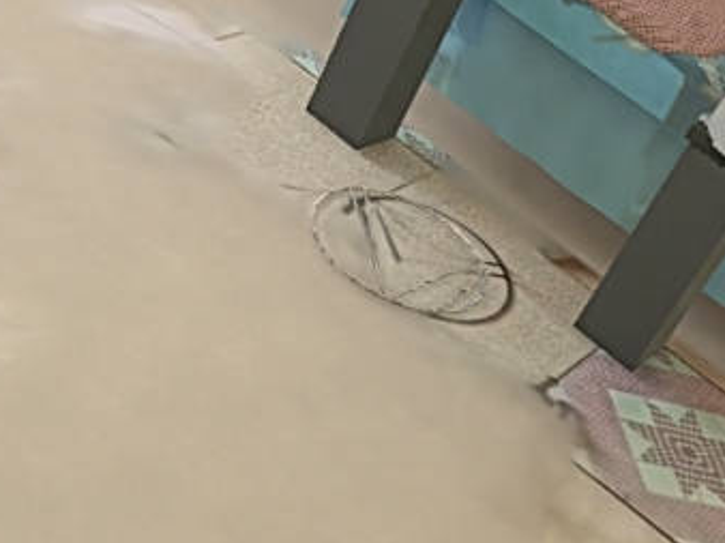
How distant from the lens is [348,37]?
9.955ft

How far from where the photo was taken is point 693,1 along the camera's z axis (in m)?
3.230

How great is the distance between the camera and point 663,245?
2.765m

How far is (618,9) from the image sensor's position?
3012 millimetres

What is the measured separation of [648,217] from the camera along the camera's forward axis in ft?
9.079

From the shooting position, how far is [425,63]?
3.085 m

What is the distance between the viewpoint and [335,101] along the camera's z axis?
3.092m

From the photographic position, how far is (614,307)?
9.367 feet

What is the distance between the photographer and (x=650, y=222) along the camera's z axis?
276.7 centimetres
